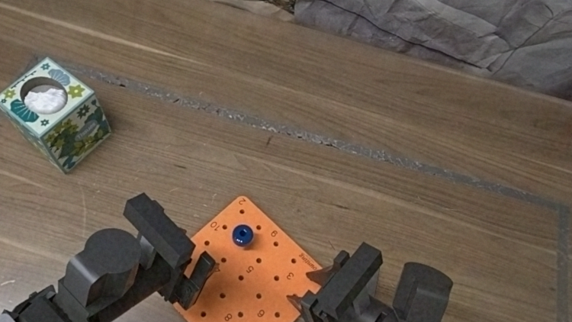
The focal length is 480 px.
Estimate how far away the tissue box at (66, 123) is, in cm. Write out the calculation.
Real span ≈ 16.4 cm
Edge pixels: (23, 75), (91, 151)
Apparent span = √((91 − 23)² + (151 − 75)²) = 102 px
Distance from the camera = focal length × real span ÷ apparent span = 480 × 16.4 ÷ 102 = 77.2 cm
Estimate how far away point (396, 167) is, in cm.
87.8
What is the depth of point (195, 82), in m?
0.946
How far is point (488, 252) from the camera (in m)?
0.809
